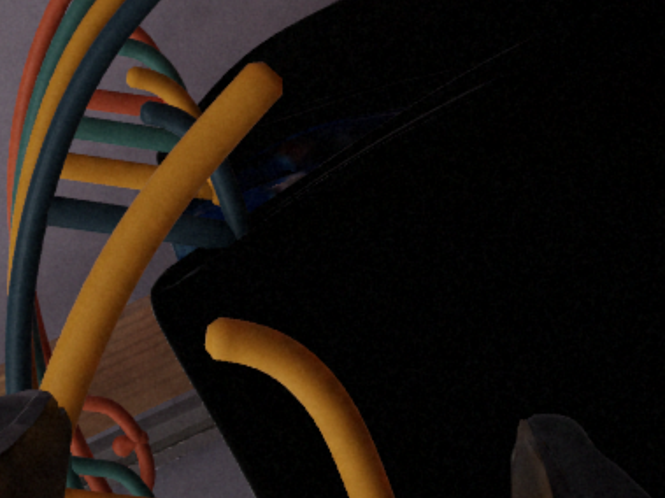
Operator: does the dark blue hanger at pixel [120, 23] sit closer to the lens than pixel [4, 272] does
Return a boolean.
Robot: True
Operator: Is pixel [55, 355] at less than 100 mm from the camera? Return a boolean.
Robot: False
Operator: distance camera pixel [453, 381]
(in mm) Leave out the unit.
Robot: 410
